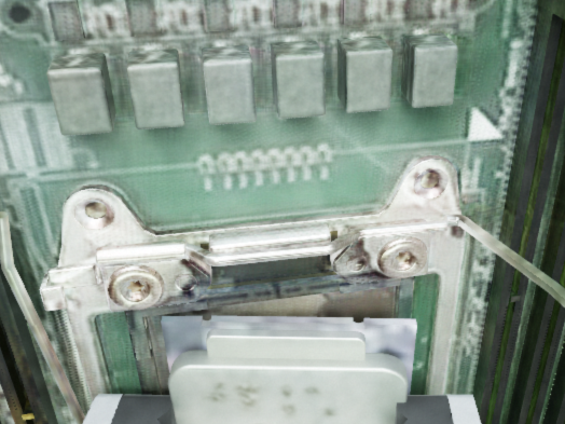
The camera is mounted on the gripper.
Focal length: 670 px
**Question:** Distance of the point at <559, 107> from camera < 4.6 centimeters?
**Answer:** nope

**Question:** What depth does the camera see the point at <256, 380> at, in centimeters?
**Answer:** Around 11.9 centimeters.

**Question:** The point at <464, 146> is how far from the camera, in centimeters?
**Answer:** Around 11.5 centimeters.

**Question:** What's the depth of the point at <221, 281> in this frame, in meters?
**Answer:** The camera is 0.121 meters from the point at <221, 281>.

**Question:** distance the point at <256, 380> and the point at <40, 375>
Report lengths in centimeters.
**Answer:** Close to 4.1 centimeters.

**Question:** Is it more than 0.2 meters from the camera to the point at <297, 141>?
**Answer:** nope

